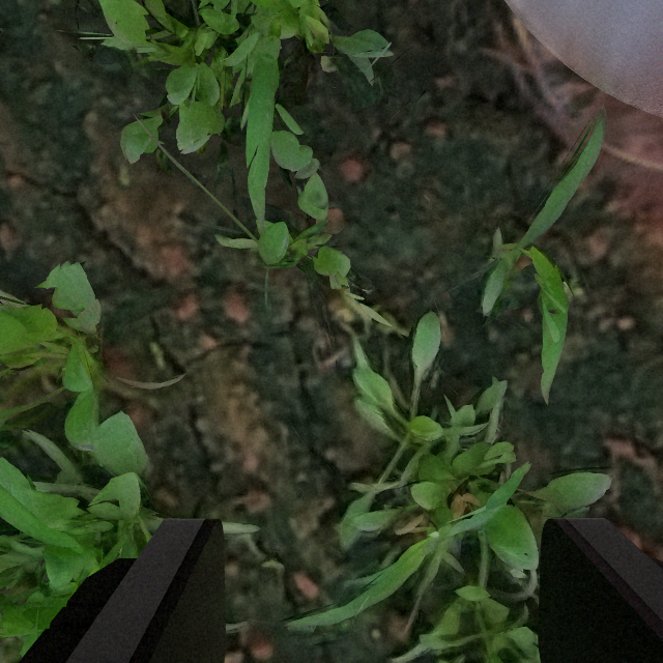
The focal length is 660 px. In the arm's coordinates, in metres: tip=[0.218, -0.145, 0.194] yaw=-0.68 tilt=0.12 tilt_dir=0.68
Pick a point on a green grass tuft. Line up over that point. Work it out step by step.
Green grass tuft: at (490, 289)
Spot straight below the gripper: (333, 411)
Error right in the picture ≈ 0.068 m
Error up in the picture ≈ 0.055 m
Picture right, in the arm's axes = (cos(yaw), sin(yaw)) = (cos(-0.68), sin(-0.68)) = (0.778, -0.629)
Picture up, in the arm's axes = (-sin(yaw), cos(yaw)) = (0.629, 0.778)
Move = error right * picture right + error up * picture up = 0.068 * (0.778, -0.629) + 0.055 * (0.629, 0.778) = (0.087, 0.000) m
Target = tip + move = (0.218, -0.145) + (0.087, 0.000) = (0.305, -0.145) m
Distance to move = sqrt(0.087^2 + 0.000^2) = 0.087 m
Already lined up (within 0.02 m)? 0.087 >= 0.02, so no
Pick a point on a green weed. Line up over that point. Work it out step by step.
Green weed: at (300, 143)
Spot straight below the gripper: (333, 411)
Error right in the picture ≈ -0.015 m
Error up in the picture ≈ 0.124 m
Picture right, in the arm's axes = (cos(yaw), sin(yaw)) = (cos(-0.68), sin(-0.68)) = (0.778, -0.629)
Picture up, in the arm's axes = (-sin(yaw), cos(yaw)) = (0.629, 0.778)
Move = error right * picture right + error up * picture up = -0.015 * (0.778, -0.629) + 0.124 * (0.629, 0.778) = (0.066, 0.106) m
Target = tip + move = (0.218, -0.145) + (0.066, 0.106) = (0.284, -0.039) m
Distance to move = sqrt(0.066^2 + 0.106^2) = 0.125 m
Already lined up (within 0.02 m)? 0.125 >= 0.02, so no
